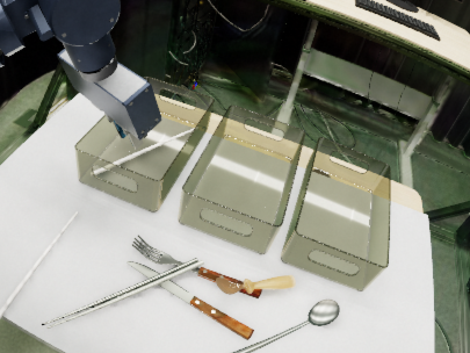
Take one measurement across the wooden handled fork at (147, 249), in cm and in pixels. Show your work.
True span ≈ 6.4 cm
Opposite edges: (134, 241), (171, 264)
Span in the image = √((171 - 134)² + (264 - 241)²) = 44 px
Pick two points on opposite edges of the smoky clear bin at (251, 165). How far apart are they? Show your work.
True span ≈ 15.9 cm
Opposite edges: (197, 160), (289, 195)
Span in the image = √((289 - 197)² + (195 - 160)²) = 98 px
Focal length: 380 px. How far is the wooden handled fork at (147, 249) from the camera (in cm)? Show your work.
Depth = focal length × true span / span in the image = 380 × 6.4 / 44 = 55.3 cm
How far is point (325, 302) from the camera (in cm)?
53.0
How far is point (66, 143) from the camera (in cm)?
68.6
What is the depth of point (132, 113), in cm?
45.0
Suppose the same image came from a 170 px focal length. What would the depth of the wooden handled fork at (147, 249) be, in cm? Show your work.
Depth = focal length × true span / span in the image = 170 × 6.4 / 44 = 24.7 cm
